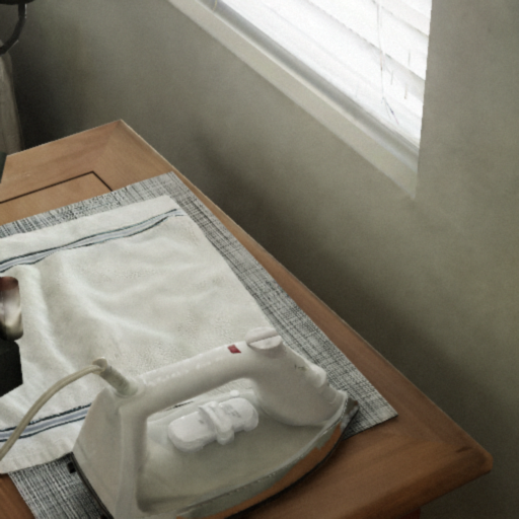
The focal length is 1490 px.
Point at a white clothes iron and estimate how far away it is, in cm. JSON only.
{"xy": [117, 445], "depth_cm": 115.2}
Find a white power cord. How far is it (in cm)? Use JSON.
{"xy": [95, 367], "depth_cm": 111.8}
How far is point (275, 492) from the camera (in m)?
1.224
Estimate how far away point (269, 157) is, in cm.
161.6
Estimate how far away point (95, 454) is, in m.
1.183
